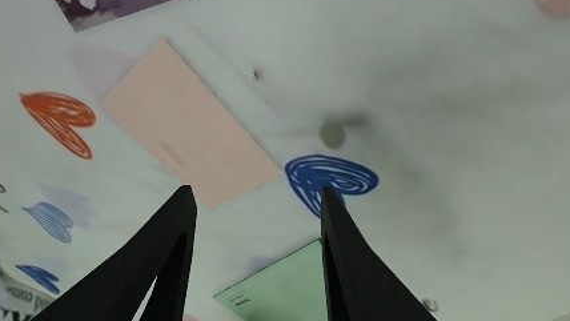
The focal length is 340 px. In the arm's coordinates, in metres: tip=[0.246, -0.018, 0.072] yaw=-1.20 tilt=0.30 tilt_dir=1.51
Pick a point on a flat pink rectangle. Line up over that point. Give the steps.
Flat pink rectangle: pixel (201, 131)
Going straight down, the gripper lands at: (327, 54)
Gap right in the picture ≈ -0.102 m
Gap up in the picture ≈ -0.076 m
Picture right, in the arm's axes = (cos(yaw), sin(yaw)) = (cos(-1.20), sin(-1.20)) = (0.362, -0.932)
Picture up, in the arm's axes = (-sin(yaw), cos(yaw)) = (0.932, 0.362)
Move = gap right · picture right + gap up · picture up = -0.102 · (0.362, -0.932) + (-0.076) · (0.932, 0.362) = (-0.108, 0.068) m
Goal = tip + move = (0.246, -0.018) + (-0.108, 0.068) = (0.138, 0.050) m
Length of the move = √((-0.108)² + 0.068²) = 0.128 m
Lined up to begin with (within 0.02 m)? 0.128 ≥ 0.02, so no
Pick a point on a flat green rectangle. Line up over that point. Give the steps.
Flat green rectangle: pixel (277, 312)
Going straight down, the gripper lands at: (327, 54)
Gap right in the picture ≈ -0.037 m
Gap up in the picture ≈ -0.332 m
Picture right, in the arm's axes = (cos(yaw), sin(yaw)) = (cos(-1.20), sin(-1.20)) = (0.362, -0.932)
Picture up, in the arm's axes = (-sin(yaw), cos(yaw)) = (0.932, 0.362)
Move = gap right · picture right + gap up · picture up = -0.037 · (0.362, -0.932) + (-0.332) · (0.932, 0.362) = (-0.323, -0.086) m
Goal = tip + move = (0.246, -0.018) + (-0.323, -0.086) = (-0.077, -0.104) m
Length of the move = √((-0.323)² + (-0.086)²) = 0.334 m
Lined up to begin with (within 0.02 m)? 0.334 ≥ 0.02, so no
